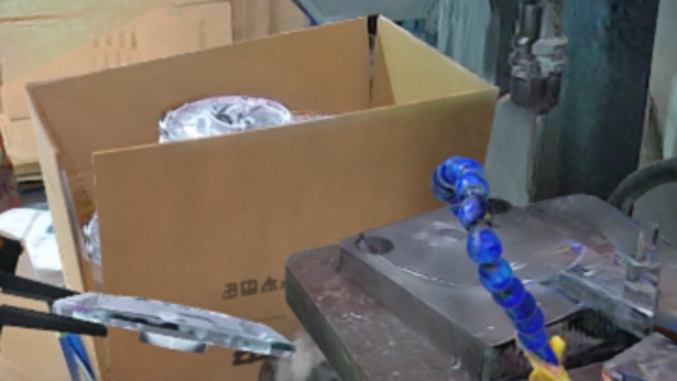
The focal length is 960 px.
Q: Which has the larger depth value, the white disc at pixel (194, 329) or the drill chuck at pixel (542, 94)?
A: the drill chuck
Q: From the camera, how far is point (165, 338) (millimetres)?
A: 529 millimetres
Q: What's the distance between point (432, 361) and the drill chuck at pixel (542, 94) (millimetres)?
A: 167 millimetres
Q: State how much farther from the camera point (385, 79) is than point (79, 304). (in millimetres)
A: 705 millimetres
